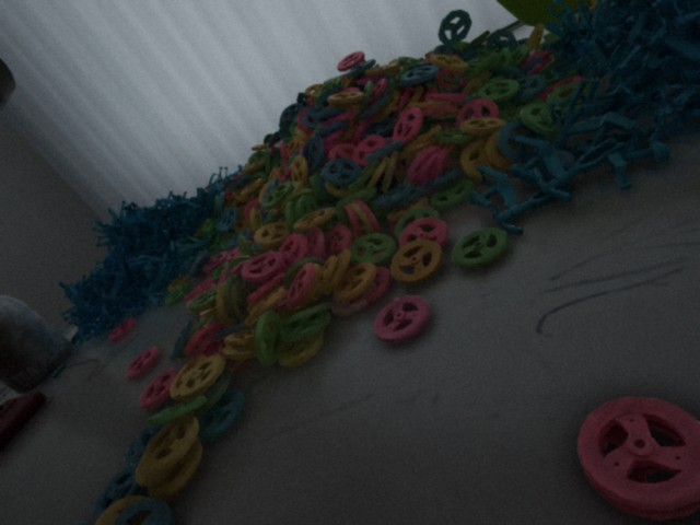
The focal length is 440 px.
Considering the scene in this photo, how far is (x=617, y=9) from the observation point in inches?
12.41

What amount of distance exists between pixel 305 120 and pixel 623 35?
0.26 m

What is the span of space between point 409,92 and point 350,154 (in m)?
0.07

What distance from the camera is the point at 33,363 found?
0.46 meters

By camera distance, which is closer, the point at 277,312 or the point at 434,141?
the point at 277,312

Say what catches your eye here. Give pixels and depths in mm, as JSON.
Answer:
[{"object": "pink wheel", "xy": [687, 459], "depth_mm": 106}, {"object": "green disc", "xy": [462, 263], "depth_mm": 224}]

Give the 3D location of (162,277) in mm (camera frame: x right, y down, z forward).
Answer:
(-198, 16, 464)

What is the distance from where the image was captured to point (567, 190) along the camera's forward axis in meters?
0.23

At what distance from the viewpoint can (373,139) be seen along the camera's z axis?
35.1cm

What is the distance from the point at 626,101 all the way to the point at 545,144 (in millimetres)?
47

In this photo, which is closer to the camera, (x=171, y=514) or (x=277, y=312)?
(x=171, y=514)

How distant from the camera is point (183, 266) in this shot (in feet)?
1.52

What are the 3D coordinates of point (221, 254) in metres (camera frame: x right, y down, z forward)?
(-0.131, -0.008, 0.447)

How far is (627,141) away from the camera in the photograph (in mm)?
228

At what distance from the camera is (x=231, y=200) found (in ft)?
1.71

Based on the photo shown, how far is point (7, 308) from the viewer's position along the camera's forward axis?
1.474ft

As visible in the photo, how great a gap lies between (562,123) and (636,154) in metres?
0.07

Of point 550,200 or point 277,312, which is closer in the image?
point 550,200
